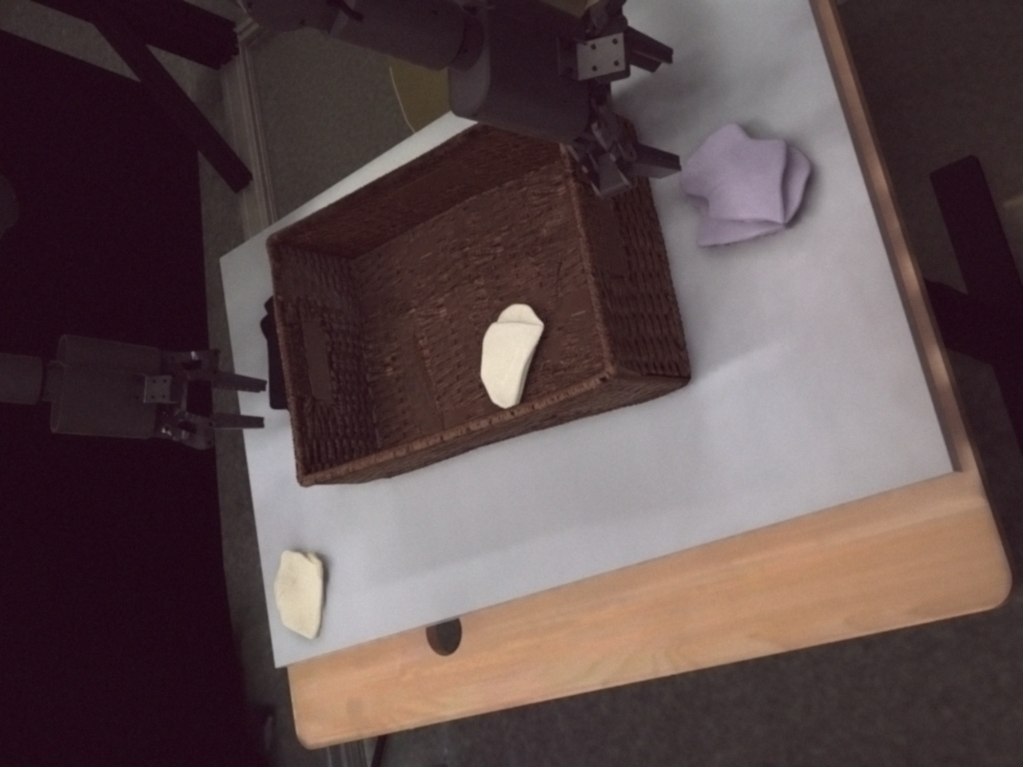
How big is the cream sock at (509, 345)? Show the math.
Physical span ≈ 9.6 cm
Edges: (492, 400), (523, 304)
Span in pixels = sqrt((523 - 492)^2 + (400 - 304)^2) = 101 px
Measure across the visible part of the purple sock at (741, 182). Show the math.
Physical span ≈ 7.1 cm
Edges: (728, 221), (758, 139)
Span in pixels = sqrt((758 - 728)^2 + (221 - 139)^2) = 87 px
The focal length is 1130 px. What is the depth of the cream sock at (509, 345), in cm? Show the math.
Depth = focal length * physical span / span in pixels = 1130 * 9.6 / 101 = 107.4 cm
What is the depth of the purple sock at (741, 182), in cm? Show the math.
Depth = focal length * physical span / span in pixels = 1130 * 7.1 / 87 = 92.2 cm
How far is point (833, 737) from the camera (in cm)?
148.2
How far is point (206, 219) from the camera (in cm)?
250.0
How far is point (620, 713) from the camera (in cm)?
169.3
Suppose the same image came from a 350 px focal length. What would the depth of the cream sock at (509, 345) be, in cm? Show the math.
Depth = focal length * physical span / span in pixels = 350 * 9.6 / 101 = 33.3 cm
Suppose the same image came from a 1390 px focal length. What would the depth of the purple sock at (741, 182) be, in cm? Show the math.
Depth = focal length * physical span / span in pixels = 1390 * 7.1 / 87 = 113.4 cm
